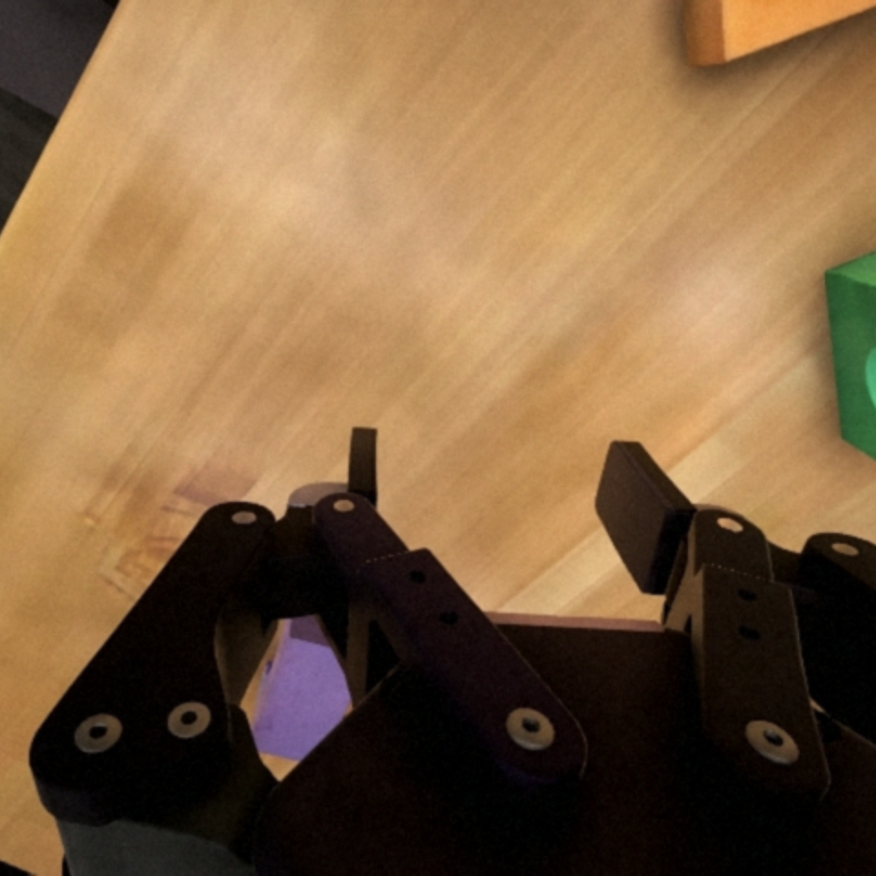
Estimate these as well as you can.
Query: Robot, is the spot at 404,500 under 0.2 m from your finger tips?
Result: Yes
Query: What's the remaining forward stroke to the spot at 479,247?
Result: Approx. 76 mm
